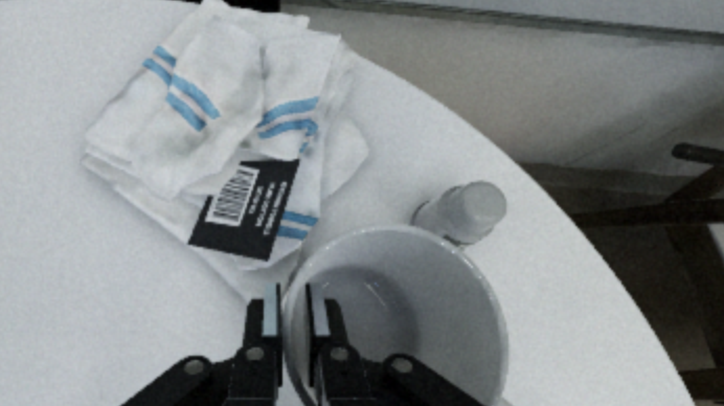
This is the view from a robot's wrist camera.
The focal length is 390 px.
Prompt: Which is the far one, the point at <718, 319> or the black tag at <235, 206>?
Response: The point at <718, 319>

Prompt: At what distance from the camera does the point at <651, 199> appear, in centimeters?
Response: Approx. 136.8 centimeters

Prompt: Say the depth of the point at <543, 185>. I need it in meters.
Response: Approx. 1.291 meters

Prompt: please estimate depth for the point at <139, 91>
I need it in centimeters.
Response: Approx. 25.8 centimeters

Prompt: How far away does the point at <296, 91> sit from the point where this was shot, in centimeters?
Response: Approx. 27.0 centimeters

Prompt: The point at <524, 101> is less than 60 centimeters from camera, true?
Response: No

